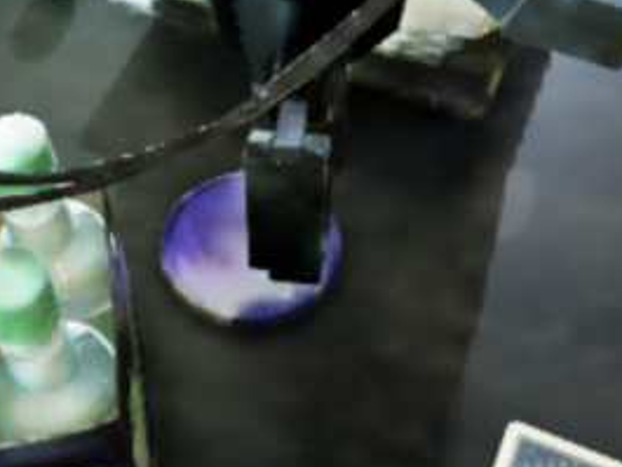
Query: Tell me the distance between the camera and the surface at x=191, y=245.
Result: Approx. 499 millimetres
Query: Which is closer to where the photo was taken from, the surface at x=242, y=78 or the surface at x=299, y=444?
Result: The surface at x=299, y=444
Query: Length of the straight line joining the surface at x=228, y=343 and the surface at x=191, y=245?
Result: Approx. 54 millimetres
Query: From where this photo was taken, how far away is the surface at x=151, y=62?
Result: Approx. 579 millimetres
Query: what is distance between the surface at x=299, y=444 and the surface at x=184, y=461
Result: Approx. 50 millimetres
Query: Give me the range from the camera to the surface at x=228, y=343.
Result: Approx. 475 millimetres
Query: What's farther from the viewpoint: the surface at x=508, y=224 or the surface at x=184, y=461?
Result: The surface at x=508, y=224
